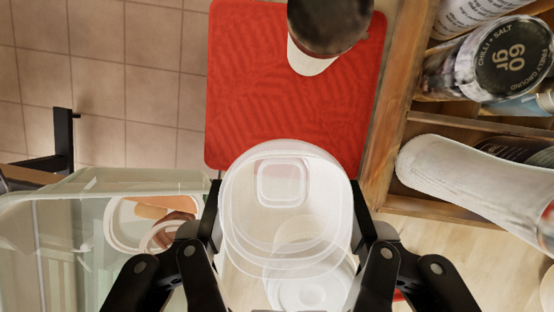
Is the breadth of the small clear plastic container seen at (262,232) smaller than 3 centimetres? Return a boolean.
False

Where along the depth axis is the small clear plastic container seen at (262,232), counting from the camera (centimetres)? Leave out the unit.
13.6

